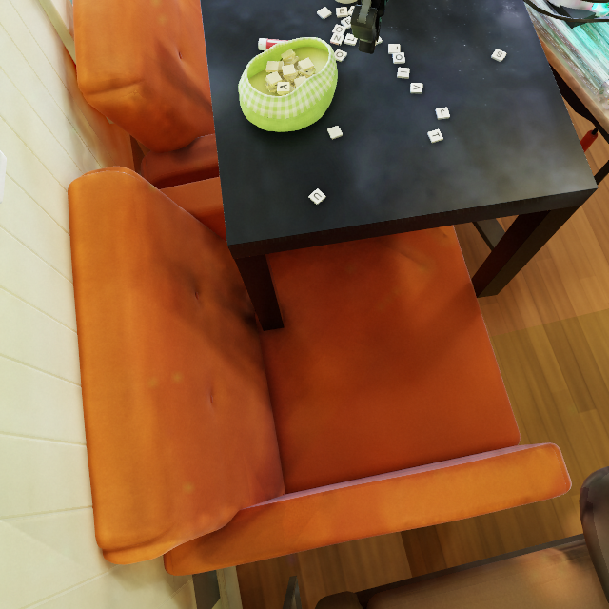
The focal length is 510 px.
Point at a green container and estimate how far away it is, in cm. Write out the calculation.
Pixel: (257, 101)
Edges: (238, 92), (337, 78)
Size in the image = sqrt((337 - 238)**2 + (92 - 78)**2) = 100 px
Actual size ~ 15.4 cm
Depth = focal length * actual size / size in the image = 510 * 15.4 / 100 = 78.5 cm
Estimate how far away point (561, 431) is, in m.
1.501
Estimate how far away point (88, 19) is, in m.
0.931
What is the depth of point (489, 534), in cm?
141.8
